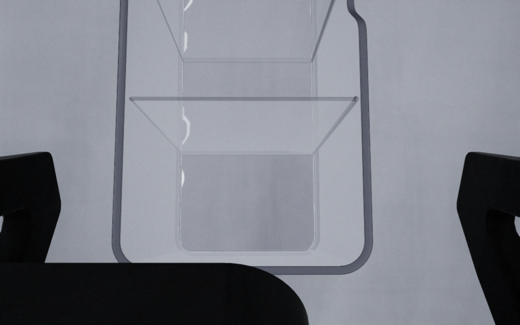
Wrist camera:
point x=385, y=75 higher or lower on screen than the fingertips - higher
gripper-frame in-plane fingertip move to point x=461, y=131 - 88 millimetres to the right and 36 millimetres down
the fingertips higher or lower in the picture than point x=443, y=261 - higher
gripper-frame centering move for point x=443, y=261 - 77 millimetres to the right and 82 millimetres down
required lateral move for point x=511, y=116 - right
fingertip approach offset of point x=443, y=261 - 78 millimetres
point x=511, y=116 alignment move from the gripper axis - 110 millimetres to the right and 30 millimetres down
